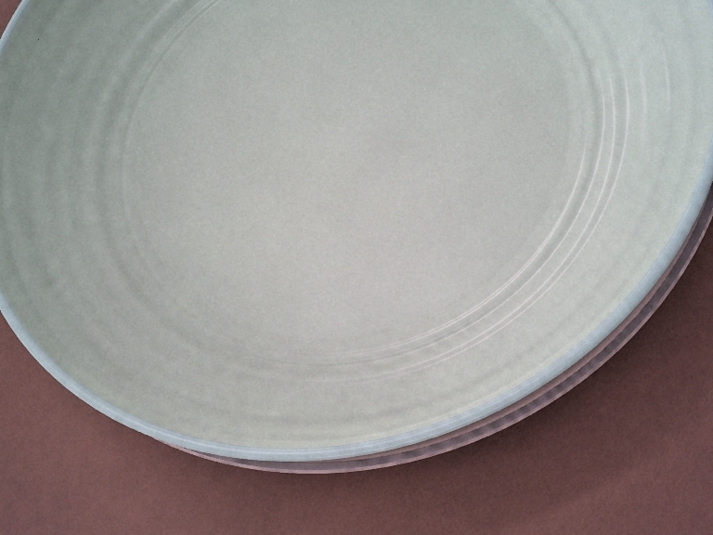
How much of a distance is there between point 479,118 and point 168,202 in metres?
0.089

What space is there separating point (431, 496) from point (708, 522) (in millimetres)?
65

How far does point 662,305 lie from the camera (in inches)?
10.54

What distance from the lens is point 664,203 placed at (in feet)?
0.808

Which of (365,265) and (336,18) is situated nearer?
(365,265)

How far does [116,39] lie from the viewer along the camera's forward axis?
1.043ft

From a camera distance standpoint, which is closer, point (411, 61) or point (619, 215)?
point (619, 215)

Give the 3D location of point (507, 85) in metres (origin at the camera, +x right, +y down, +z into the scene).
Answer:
(0.041, -0.049, 0.288)

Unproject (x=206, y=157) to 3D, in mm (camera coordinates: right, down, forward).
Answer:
(-43, -31, 300)

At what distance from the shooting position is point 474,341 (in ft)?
0.836

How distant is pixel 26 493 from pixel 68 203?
0.080 m

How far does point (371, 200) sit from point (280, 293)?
0.114ft

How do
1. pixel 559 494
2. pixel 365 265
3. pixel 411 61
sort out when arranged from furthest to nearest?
pixel 411 61 → pixel 365 265 → pixel 559 494

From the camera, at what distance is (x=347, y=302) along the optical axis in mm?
271

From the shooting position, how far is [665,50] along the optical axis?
0.268 m

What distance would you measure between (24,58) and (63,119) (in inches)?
0.81

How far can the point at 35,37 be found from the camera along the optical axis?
30.7 cm

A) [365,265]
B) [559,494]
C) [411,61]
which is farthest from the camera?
[411,61]

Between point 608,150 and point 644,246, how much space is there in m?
0.037

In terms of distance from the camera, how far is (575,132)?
0.277m

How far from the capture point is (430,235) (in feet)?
0.899

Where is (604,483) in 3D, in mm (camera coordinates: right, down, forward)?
(59, 52, 253)

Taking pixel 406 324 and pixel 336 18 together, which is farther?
pixel 336 18
